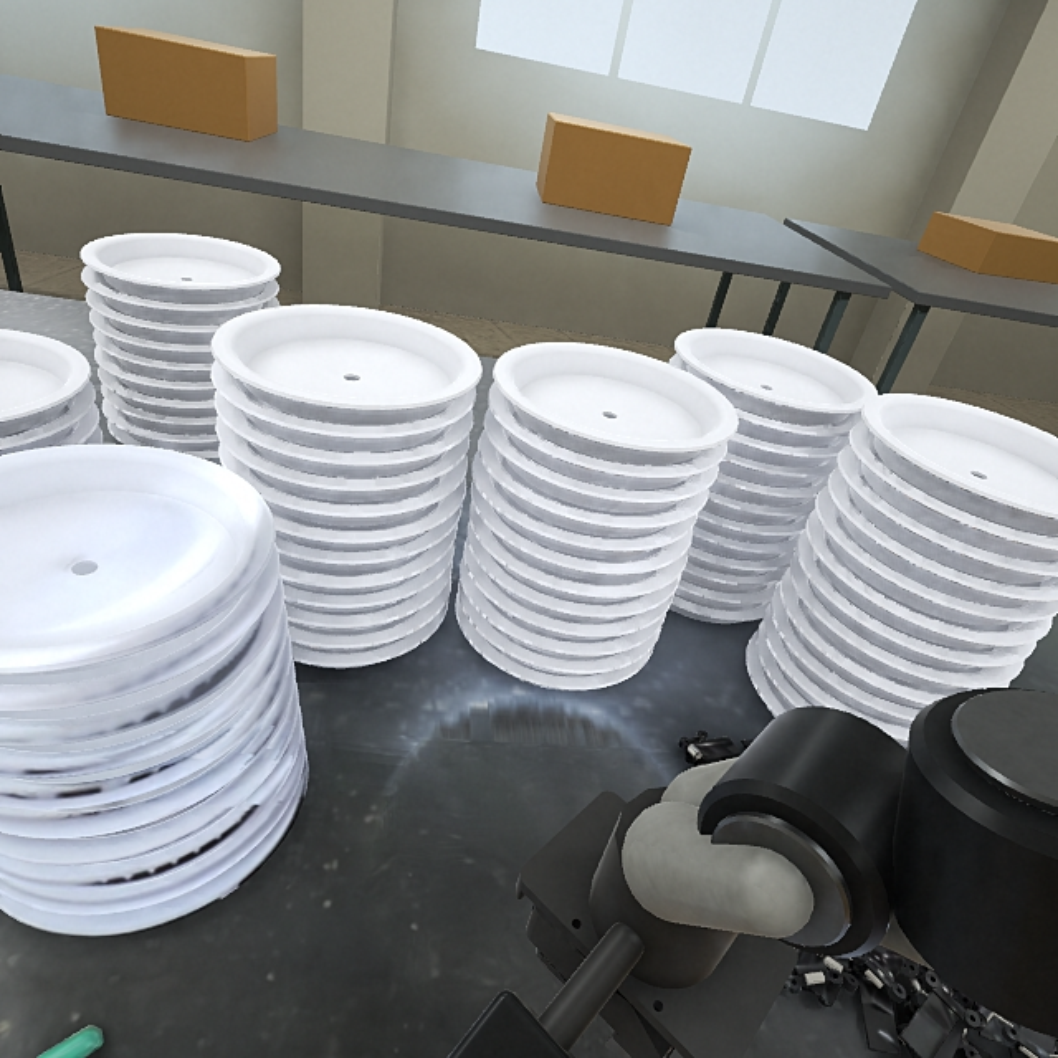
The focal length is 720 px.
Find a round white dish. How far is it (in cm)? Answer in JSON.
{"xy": [539, 379], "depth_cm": 56.1}
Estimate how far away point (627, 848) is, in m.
0.25
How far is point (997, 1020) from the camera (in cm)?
41.1
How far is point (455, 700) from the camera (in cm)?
56.2
